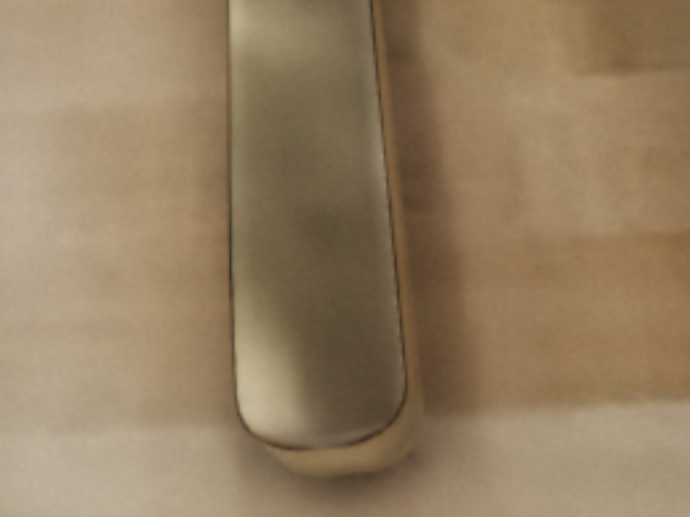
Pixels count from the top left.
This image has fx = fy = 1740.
Q: Work out how far the spot at column 483, row 177 is from the camera's viewpoint. [cm] No need to be exact. Answer in JSON.
A: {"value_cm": 27}
Q: depth from camera for the utensil at column 315, row 174
[cm] No need to be exact. Answer in JSON.
A: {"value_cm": 25}
Q: Does the spot at column 166, row 9 lie beyond 21 cm of the camera? Answer in JSON.
A: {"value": true}
Q: Is distance camera to the spot at column 211, row 9 smaller than 40 cm? Answer in JSON.
A: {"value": true}
